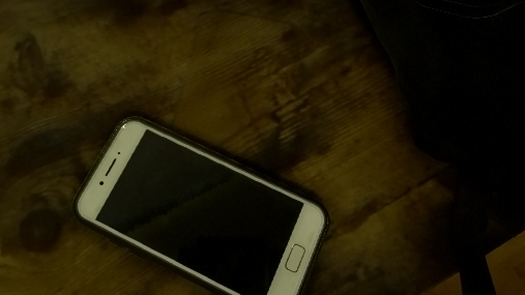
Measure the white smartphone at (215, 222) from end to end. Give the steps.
Actual size ≈ 14.2 cm
Edges: (95, 162), (313, 271)
Size in pixels = √((313 - 95)² + (271 - 162)²) = 244 px
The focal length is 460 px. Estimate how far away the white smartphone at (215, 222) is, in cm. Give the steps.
Distance from the camera = focal length · actual size / size in pixels = 460 · 14.2 / 244 = 26.8 cm
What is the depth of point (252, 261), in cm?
25.8
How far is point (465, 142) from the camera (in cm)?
26.6
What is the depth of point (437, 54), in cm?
22.6
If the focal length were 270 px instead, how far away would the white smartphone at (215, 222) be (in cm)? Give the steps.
Distance from the camera = focal length · actual size / size in pixels = 270 · 14.2 / 244 = 15.7 cm
